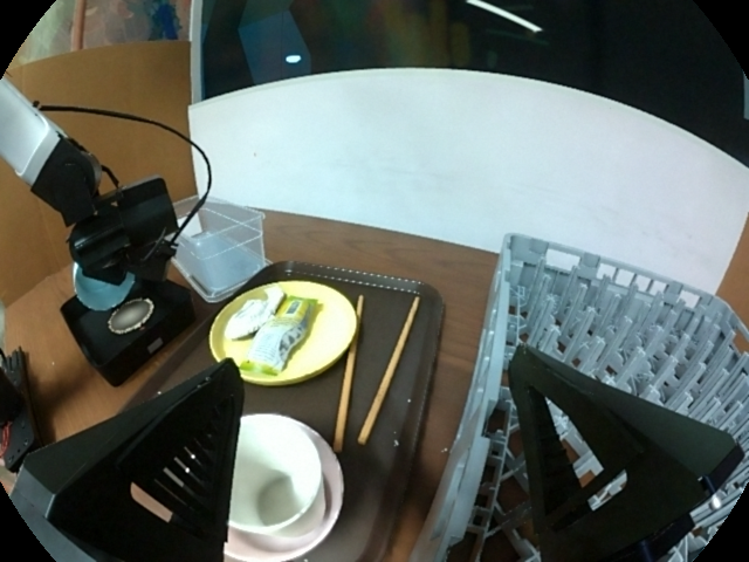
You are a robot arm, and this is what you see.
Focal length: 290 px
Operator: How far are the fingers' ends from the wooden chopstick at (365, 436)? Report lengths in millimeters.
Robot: 181 millimeters
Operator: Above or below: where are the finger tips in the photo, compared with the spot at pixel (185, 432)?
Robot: above
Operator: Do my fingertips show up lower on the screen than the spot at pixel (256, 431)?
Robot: no
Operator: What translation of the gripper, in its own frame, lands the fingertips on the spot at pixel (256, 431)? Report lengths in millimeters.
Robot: left: 78 millimeters, down: 96 millimeters and forward: 35 millimeters
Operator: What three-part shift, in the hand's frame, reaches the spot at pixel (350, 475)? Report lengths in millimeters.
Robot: left: 19 millimeters, down: 173 millimeters and forward: 42 millimeters
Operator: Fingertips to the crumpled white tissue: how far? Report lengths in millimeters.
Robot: 305 millimeters
